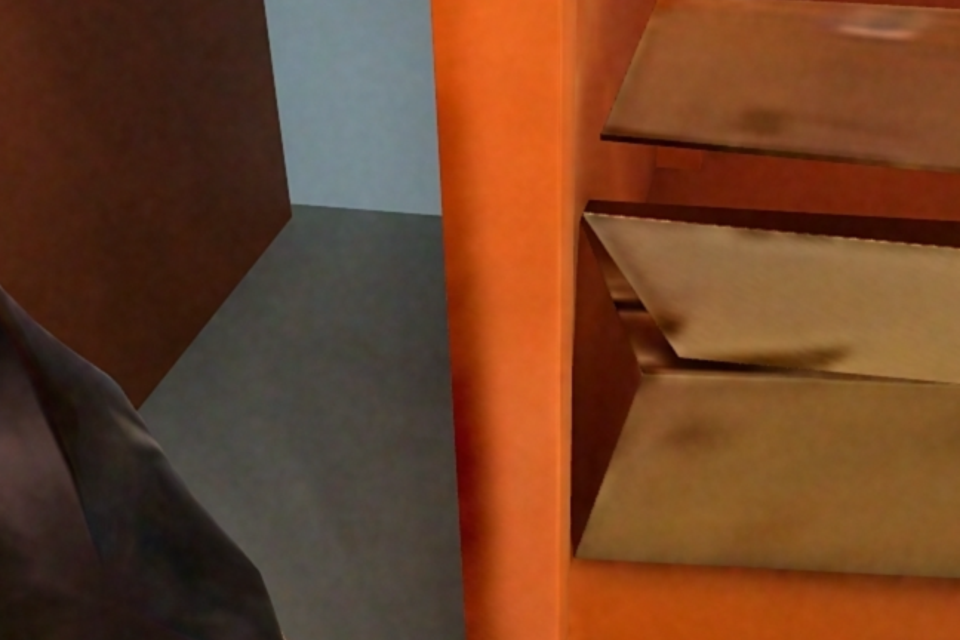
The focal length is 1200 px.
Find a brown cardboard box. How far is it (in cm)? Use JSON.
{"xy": [682, 406], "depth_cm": 56.8}
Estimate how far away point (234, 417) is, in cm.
104.5
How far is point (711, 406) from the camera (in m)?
0.564
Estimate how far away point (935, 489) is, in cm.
58.0
